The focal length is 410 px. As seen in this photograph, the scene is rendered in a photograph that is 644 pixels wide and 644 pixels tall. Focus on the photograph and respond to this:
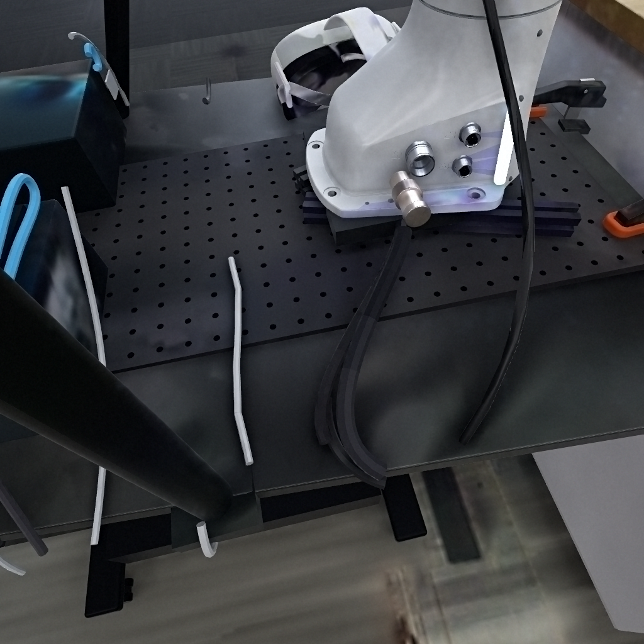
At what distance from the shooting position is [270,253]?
421 millimetres

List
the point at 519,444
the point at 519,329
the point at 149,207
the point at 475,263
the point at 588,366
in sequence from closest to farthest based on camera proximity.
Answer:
the point at 519,329 → the point at 519,444 → the point at 588,366 → the point at 475,263 → the point at 149,207

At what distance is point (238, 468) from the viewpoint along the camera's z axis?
308mm

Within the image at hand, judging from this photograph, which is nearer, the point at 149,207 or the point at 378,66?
the point at 378,66

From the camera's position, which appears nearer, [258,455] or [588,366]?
[258,455]

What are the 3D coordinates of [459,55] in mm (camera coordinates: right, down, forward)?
(103, -199, 310)

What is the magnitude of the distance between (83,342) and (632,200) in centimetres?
56.1

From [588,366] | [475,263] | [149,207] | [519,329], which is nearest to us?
[519,329]

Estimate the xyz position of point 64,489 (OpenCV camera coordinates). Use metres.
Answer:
(-0.191, 0.124, 0.307)

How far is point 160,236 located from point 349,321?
23.2cm

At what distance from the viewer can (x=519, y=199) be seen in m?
0.441

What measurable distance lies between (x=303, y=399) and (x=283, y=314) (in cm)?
8.4

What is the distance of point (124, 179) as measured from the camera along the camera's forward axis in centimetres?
50.5

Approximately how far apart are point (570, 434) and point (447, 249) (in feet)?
0.640

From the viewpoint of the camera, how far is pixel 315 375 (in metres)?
0.348

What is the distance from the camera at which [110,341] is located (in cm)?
37.4

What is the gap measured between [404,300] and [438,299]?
0.031 m

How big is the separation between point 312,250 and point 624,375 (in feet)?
0.951

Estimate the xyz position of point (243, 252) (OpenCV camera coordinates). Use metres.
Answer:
(-0.080, -0.071, 0.424)

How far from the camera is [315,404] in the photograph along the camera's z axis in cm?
33.3

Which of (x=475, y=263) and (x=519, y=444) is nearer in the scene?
(x=519, y=444)

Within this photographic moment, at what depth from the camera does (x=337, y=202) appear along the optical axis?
1.273 ft

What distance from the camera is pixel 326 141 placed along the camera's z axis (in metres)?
0.404
